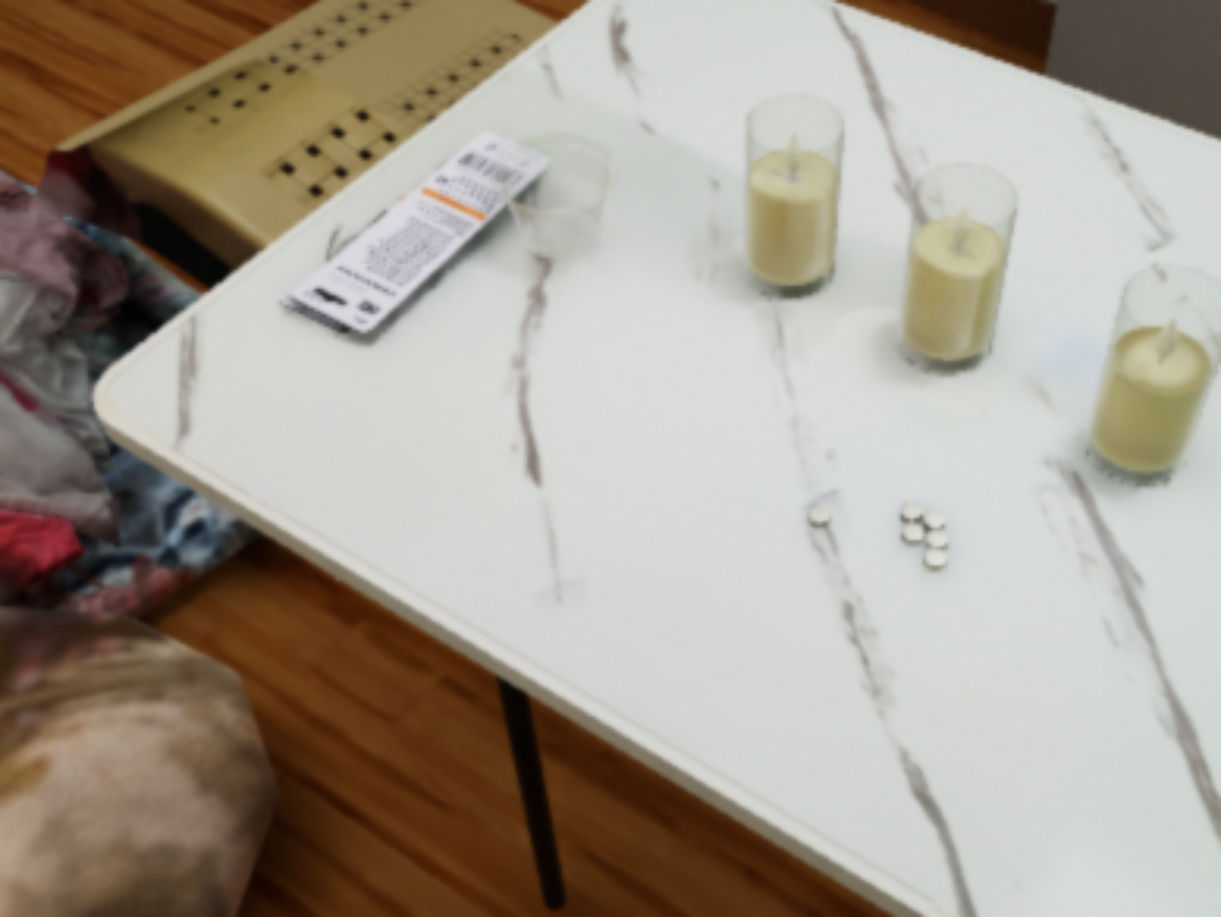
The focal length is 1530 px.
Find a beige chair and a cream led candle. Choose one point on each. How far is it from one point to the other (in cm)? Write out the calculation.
Beige chair: at (340, 58), depth ~ 158.1 cm
Cream led candle: at (1147, 425), depth ~ 73.6 cm
Gap across the image ~ 72.7 cm
Depth gap = 158.1 - 73.6 = 84.5 cm
Total distance = sqrt(gap across the image**2 + depth gap**2) = sqrt(72.7**2 + 84.5**2) = 111.5 cm
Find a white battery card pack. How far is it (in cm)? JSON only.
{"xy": [422, 243], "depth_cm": 87.3}
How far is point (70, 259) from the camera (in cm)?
157.0
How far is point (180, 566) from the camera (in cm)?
154.9
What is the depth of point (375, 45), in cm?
159.5
